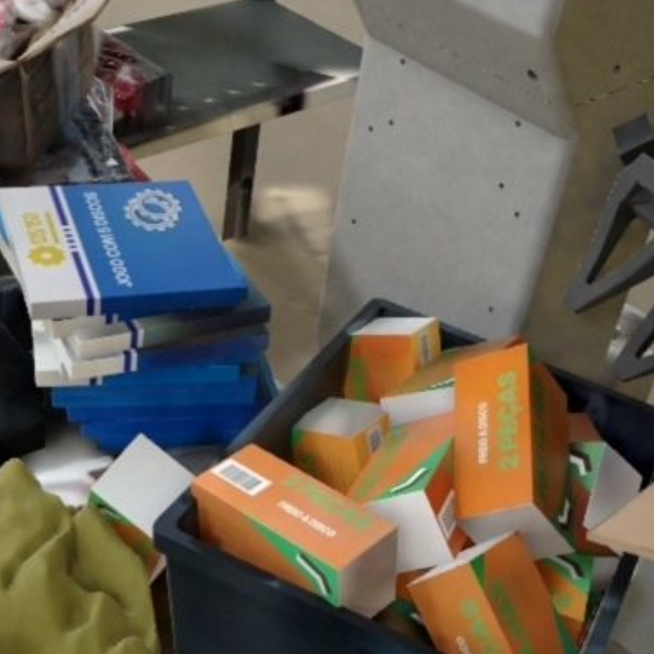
Q: Please give distance of the yellow green cloth at (18, 642) from point (96, 373). Measure in centimeters.
A: 17.1
Q: What distance is the flat parts box at (70, 228) from the camera at in centimeters?
A: 78.1
Q: Which has the lower depth value, point (261, 399) or the yellow green cloth at (18, 642)?
A: yellow green cloth at (18, 642)
Q: How far does point (412, 250) lie from the point of view of this shot in centimeters?
A: 92.6
Q: Estimate depth: point (96, 373). Measure in centimeters.
A: 73.8
Q: camera distance: point (240, 143) less than point (448, 28)?
A: no
Q: depth of point (229, 571)
Measure in centimeters.
A: 61.6
Q: Compute the norm of the vector from the flat parts box at (70, 228) to point (229, 571). Measure in centimeters.
A: 26.7
